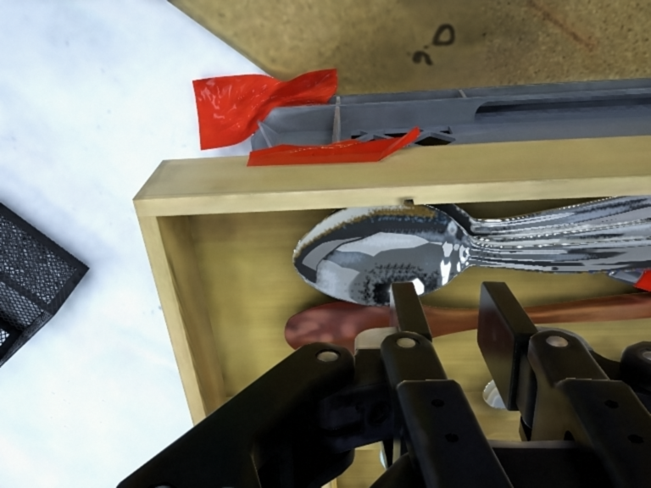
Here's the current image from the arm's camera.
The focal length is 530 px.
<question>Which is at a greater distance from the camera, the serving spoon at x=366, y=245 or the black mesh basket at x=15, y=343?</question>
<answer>The black mesh basket.</answer>
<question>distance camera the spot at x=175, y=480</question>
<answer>Approximately 8.2 cm.</answer>
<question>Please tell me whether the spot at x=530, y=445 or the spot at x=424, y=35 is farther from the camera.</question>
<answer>The spot at x=424, y=35.</answer>
